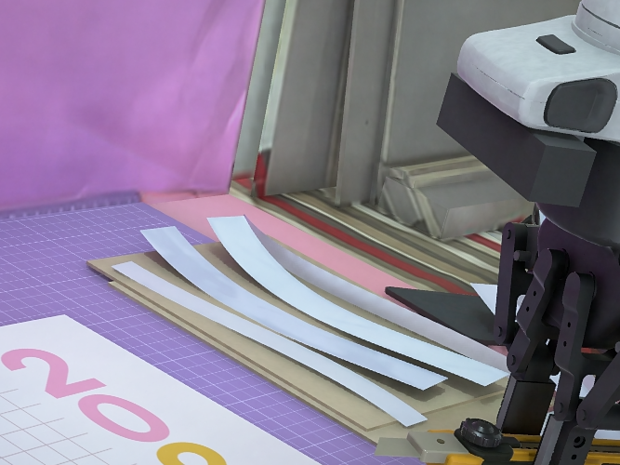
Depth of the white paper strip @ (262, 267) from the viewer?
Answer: Approximately 111.1cm
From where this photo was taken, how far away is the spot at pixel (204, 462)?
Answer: Approximately 86.8cm
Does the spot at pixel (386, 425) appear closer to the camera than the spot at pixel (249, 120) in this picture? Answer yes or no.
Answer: Yes
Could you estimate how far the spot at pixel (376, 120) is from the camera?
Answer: Approximately 131.6cm
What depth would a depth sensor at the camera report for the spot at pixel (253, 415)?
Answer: Approximately 93.7cm
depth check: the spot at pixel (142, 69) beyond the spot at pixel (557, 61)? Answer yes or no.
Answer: Yes
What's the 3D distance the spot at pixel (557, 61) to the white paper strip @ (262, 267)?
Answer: Approximately 37.3cm
